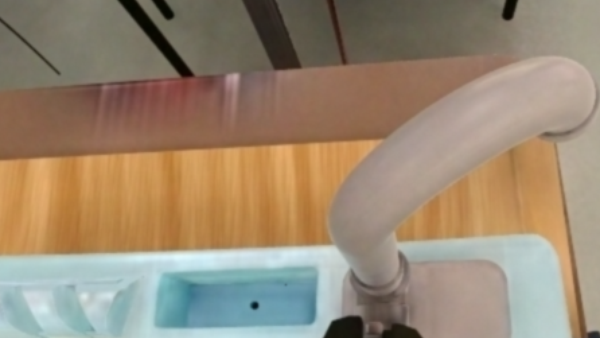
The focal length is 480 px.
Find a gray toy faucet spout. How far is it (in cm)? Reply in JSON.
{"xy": [523, 88], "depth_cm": 11.0}
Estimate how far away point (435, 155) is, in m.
0.109
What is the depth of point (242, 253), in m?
0.278
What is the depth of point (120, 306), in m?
0.266
